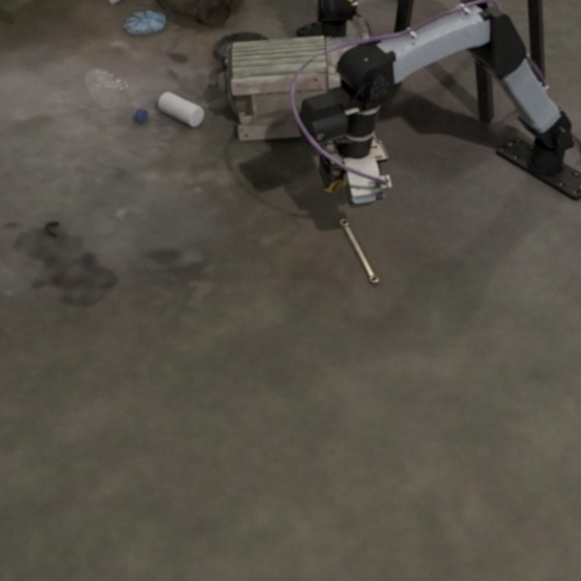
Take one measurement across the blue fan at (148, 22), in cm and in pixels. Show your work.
Physical size: about 9.6 cm
Opposite edges: (126, 22), (165, 22)
Size in the image = 165 - 126 = 39 px
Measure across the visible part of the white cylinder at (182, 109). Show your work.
Physical size: about 10.2 cm
Opposite edges: (158, 98), (202, 119)
Size in the image = sqrt((202 - 158)^2 + (119 - 98)^2) = 49 px
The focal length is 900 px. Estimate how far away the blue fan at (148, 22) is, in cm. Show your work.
Distance = focal length * physical size / size in the image = 900 * 9.6 / 39 = 221.5 cm
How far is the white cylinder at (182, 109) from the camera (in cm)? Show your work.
Distance = focal length * physical size / size in the image = 900 * 10.2 / 49 = 187.3 cm
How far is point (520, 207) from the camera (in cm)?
166.5
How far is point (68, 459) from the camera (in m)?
1.237
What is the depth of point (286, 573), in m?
1.114
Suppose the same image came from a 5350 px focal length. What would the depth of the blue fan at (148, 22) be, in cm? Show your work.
Distance = focal length * physical size / size in the image = 5350 * 9.6 / 39 = 1316.9 cm
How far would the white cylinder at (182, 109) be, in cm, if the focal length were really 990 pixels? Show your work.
Distance = focal length * physical size / size in the image = 990 * 10.2 / 49 = 206.1 cm
